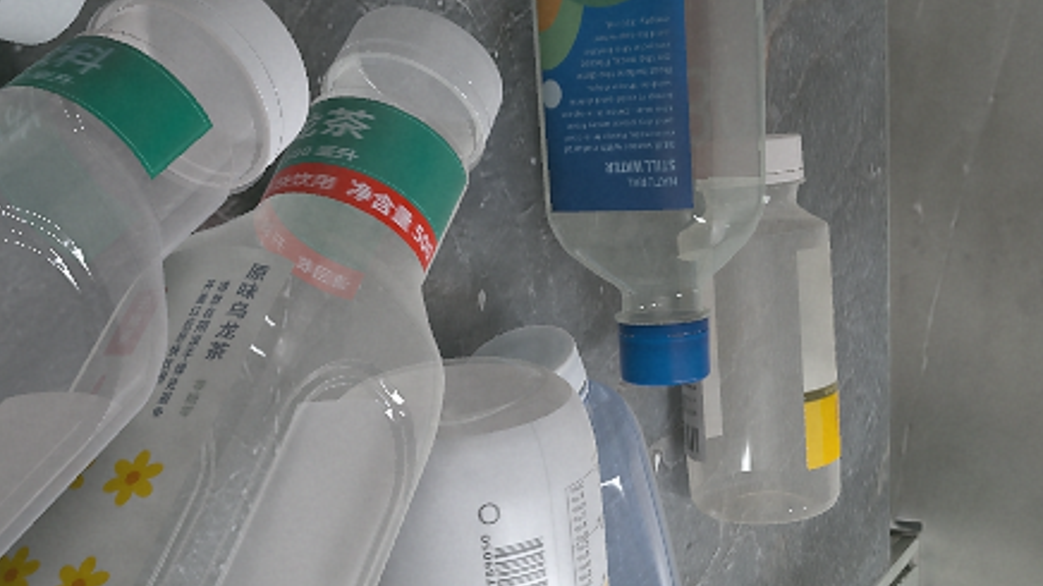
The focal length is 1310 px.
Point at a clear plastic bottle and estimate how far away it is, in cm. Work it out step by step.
Pixel: (620, 87)
Edge pixels: (540, 120), (764, 115)
Size in pixels = √((764 − 540)² + (120 − 115)²) = 224 px
True size ≈ 7.2 cm
Distance from the camera = focal length × true size ÷ size in pixels = 1310 × 7.2 ÷ 224 = 42.1 cm
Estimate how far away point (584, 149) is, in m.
0.405
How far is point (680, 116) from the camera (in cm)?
38.8
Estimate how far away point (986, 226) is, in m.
0.786
